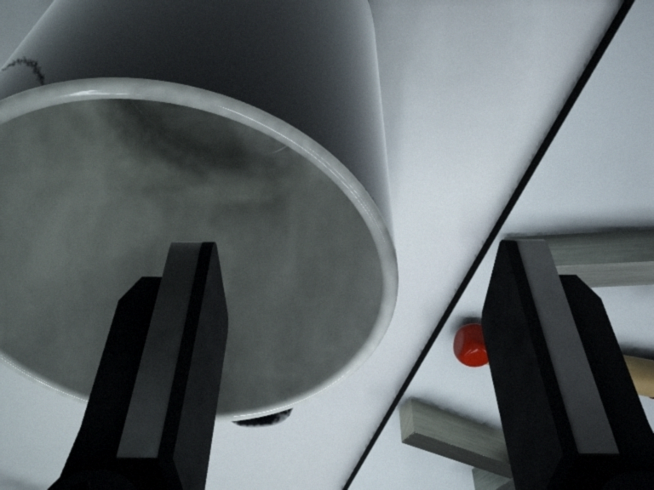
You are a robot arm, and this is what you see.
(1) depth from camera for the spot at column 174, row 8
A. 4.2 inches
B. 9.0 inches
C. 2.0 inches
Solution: A
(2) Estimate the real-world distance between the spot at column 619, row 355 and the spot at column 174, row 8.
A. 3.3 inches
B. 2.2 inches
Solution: A
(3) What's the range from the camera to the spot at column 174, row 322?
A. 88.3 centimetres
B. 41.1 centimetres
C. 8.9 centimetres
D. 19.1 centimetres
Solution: C
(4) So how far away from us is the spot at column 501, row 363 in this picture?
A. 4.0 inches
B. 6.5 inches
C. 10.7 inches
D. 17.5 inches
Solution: A
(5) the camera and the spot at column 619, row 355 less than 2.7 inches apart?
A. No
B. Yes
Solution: A
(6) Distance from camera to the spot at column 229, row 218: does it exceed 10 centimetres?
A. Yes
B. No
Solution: A
